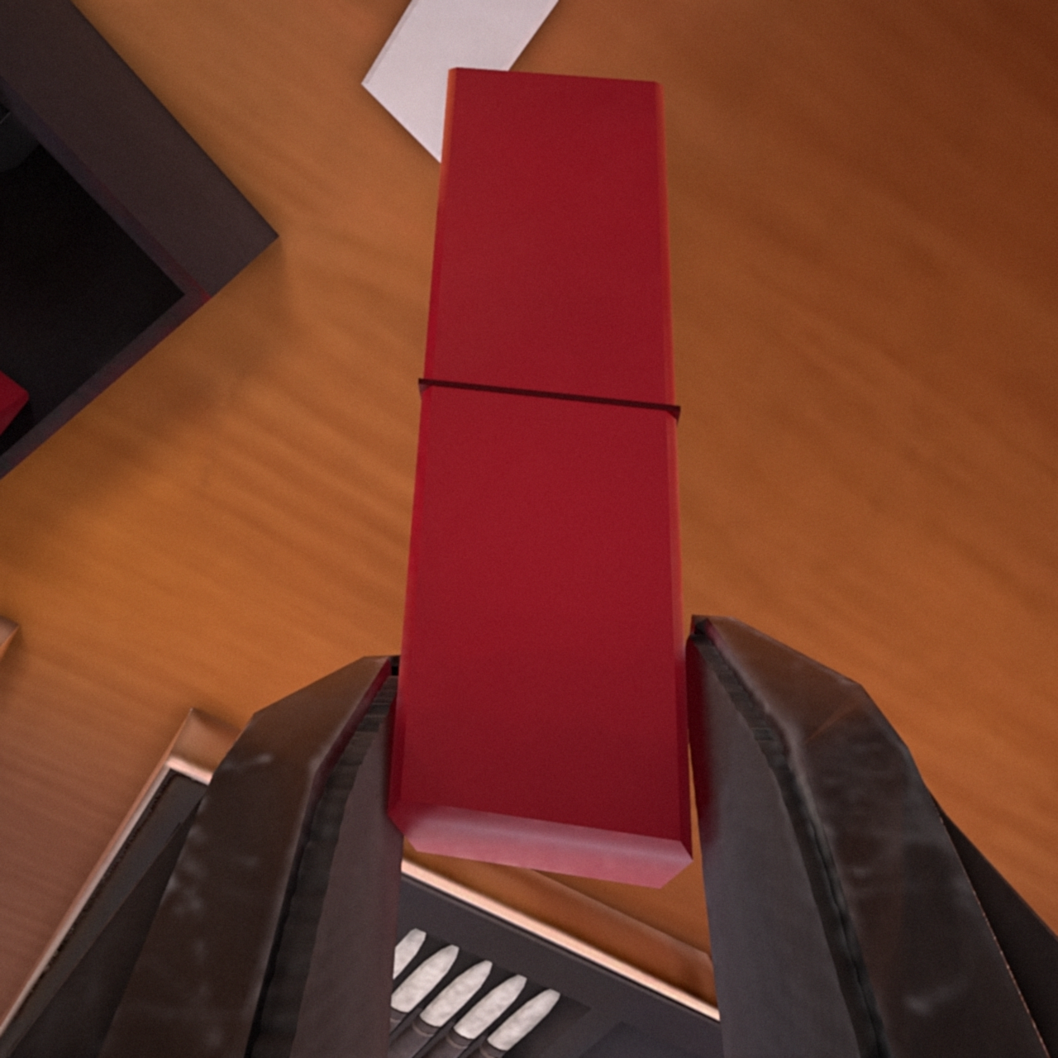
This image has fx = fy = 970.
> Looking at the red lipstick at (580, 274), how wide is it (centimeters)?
2.2
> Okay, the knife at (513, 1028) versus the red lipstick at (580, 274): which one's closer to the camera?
red lipstick
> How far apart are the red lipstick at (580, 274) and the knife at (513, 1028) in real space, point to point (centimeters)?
27.9
